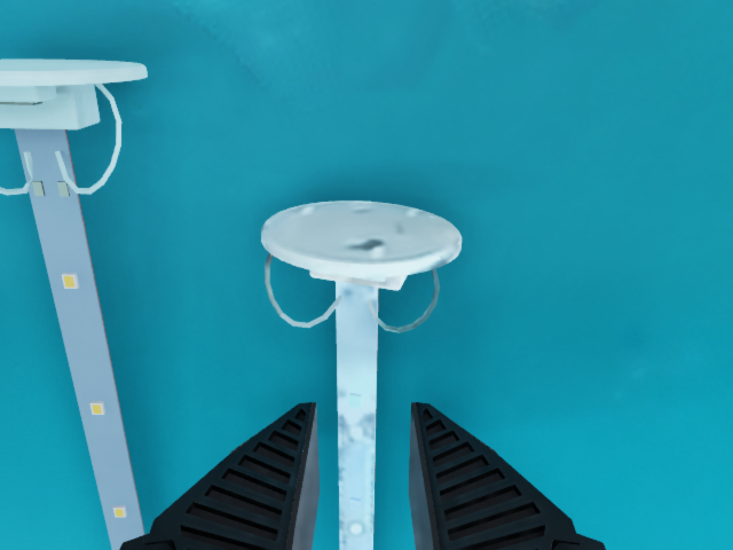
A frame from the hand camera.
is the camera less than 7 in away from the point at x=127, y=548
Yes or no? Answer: yes
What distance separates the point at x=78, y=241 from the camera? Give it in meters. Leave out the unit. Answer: 0.116
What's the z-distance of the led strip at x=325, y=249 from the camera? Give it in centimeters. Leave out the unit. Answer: 10.2
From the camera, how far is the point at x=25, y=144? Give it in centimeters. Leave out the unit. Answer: 10.8
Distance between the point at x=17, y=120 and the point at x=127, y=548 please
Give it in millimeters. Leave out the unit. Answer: 79
